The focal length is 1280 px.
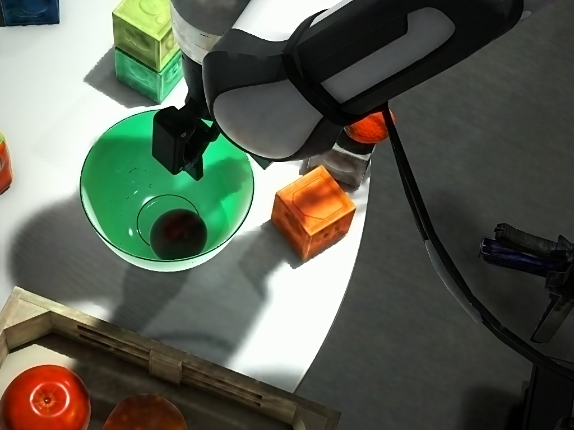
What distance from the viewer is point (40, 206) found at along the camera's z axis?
119.5 centimetres

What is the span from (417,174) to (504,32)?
141.2 centimetres

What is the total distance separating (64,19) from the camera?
129.1 cm

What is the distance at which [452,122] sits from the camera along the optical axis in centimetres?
214.1

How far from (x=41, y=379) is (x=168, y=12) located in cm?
36.2

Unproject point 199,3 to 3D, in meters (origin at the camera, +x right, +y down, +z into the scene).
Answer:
(-0.061, -0.147, 0.888)

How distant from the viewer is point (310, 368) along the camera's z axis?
115.7 centimetres

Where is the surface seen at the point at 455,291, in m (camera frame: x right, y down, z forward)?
(0.108, 0.050, 0.822)

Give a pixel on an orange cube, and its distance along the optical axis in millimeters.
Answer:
(310, 223), 1154 millimeters

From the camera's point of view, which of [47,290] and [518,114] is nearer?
[47,290]

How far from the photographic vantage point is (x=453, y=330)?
1.972m

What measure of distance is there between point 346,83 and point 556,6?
161.6 centimetres

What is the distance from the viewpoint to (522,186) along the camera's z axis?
2.098 m

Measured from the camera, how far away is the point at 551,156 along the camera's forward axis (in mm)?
2129

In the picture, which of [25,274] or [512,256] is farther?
[512,256]

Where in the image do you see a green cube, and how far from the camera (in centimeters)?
(125, 64), 123.7 centimeters

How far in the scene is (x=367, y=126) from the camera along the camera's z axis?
45.70 inches

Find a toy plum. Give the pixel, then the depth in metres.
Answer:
(177,241), 1.136 metres

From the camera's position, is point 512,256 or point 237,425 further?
point 512,256

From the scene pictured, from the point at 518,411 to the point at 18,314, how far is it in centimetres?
103.7
